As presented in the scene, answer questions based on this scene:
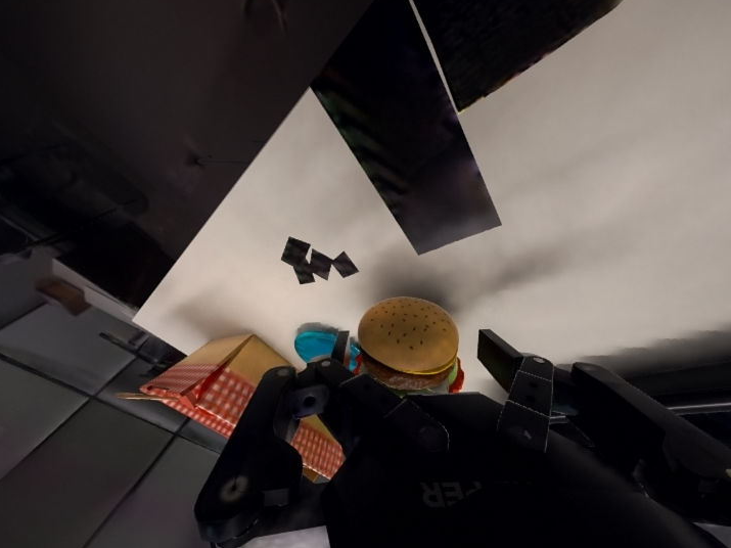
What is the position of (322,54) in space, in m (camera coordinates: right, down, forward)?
(-0.128, -0.662, 0.728)

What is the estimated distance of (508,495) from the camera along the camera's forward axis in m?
0.03

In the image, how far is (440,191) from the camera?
12.4cm

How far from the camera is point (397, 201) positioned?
13.5 centimetres

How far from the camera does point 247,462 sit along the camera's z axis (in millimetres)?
60

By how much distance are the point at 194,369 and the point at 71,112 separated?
178.1 centimetres

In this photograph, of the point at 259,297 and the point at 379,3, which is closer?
the point at 379,3

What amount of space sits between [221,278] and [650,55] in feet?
1.04

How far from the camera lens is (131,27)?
0.86 meters

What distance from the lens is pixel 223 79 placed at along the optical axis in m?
0.87

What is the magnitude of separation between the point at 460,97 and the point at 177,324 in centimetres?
50.3

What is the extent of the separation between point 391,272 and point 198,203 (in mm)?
1547

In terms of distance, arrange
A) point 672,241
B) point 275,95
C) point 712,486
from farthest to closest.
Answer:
point 275,95, point 672,241, point 712,486

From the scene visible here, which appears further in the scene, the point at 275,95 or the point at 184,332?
the point at 275,95

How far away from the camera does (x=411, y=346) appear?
129mm

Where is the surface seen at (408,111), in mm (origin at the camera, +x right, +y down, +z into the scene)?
(20, -73, 106)

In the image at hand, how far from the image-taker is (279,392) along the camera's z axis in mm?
87

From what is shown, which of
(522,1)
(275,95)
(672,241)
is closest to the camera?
(522,1)

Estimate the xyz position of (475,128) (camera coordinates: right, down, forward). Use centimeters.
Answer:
(4.9, -6.3, 10.2)

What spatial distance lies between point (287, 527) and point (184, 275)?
30.2 cm

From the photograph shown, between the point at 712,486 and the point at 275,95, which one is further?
the point at 275,95

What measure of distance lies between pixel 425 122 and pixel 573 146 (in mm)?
62

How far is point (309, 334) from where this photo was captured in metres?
0.26
